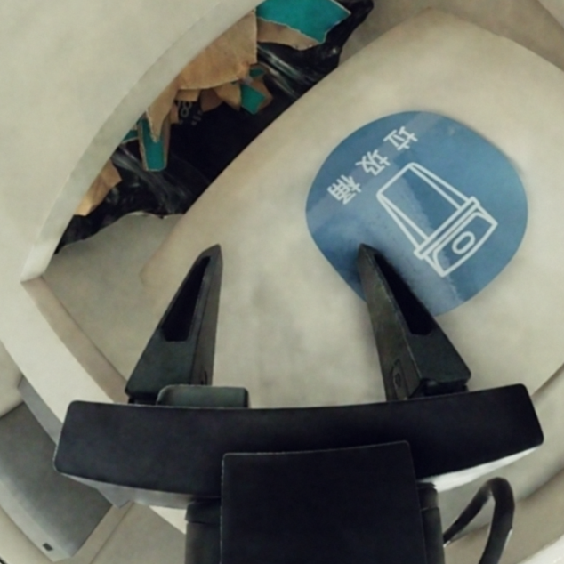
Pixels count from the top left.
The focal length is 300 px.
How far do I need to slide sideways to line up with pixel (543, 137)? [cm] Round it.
It's 12 cm right.
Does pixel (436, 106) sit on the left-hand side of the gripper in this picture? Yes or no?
No.
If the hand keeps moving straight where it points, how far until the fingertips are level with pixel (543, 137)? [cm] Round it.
2 cm.
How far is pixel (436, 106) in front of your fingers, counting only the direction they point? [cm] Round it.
About 5 cm.
